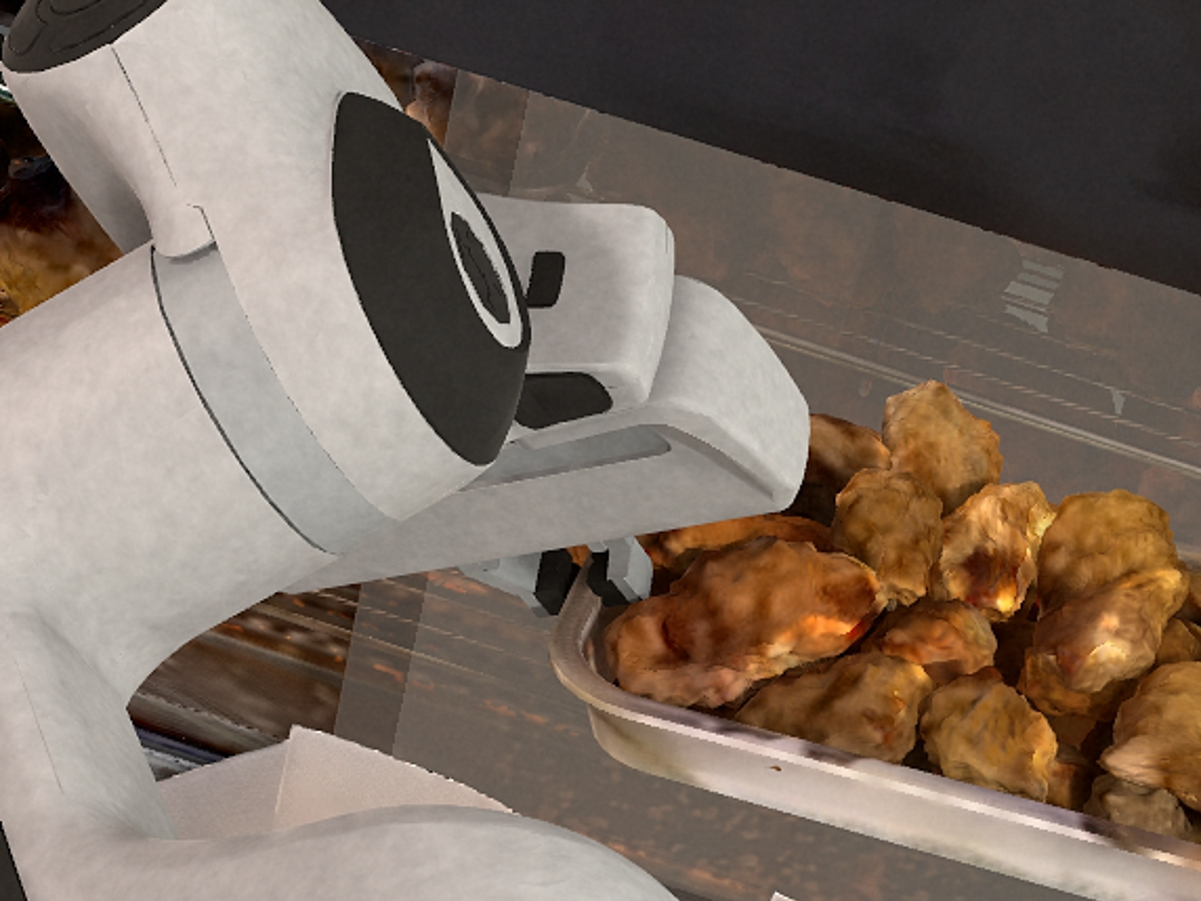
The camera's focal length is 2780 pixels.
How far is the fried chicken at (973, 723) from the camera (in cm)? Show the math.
Real size ≈ 4.6 cm
Opposite edges: (917, 708), (1057, 745)
Size in the image = √((1057 − 917)² + (745 − 708)²) = 145 px
Depth = focal length × real size / size in the image = 2780 × 4.6 / 145 = 88.2 cm
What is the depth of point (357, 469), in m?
0.69
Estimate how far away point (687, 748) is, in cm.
89.0
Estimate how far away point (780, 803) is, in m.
0.90
